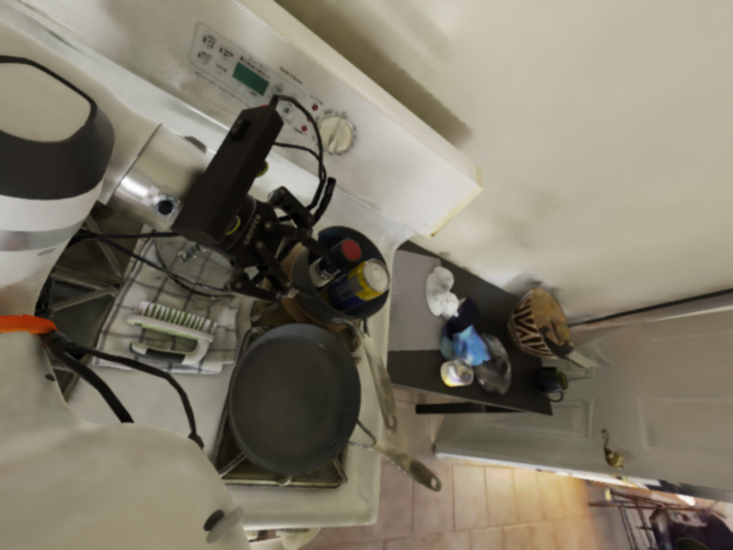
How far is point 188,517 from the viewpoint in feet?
0.40

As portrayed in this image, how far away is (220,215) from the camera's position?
0.24m

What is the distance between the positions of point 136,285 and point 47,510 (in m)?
0.40

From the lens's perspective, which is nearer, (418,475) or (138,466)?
(138,466)

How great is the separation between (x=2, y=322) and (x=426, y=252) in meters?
1.07

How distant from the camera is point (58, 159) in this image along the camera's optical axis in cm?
17.5

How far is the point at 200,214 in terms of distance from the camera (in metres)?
0.23

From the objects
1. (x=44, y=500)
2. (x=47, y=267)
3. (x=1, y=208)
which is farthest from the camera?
(x=47, y=267)

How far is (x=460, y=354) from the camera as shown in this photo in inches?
41.20

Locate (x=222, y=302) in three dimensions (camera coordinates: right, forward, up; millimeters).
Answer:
(-233, 507, -44)

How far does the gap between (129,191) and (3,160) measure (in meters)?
0.10

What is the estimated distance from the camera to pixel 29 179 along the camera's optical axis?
166 mm

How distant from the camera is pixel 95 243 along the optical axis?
0.45 m

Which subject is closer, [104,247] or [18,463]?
[18,463]

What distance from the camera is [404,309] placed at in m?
0.99

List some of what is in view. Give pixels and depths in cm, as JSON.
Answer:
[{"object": "black frying pan", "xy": [290, 392], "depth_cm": 48.4}, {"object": "scrubbing brush", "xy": [174, 320], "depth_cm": 42.4}, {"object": "stove grate", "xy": [273, 484], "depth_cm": 45.5}]

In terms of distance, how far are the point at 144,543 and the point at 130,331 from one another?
38.8cm

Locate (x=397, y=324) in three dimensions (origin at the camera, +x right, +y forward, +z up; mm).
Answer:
(94, 948, -149)
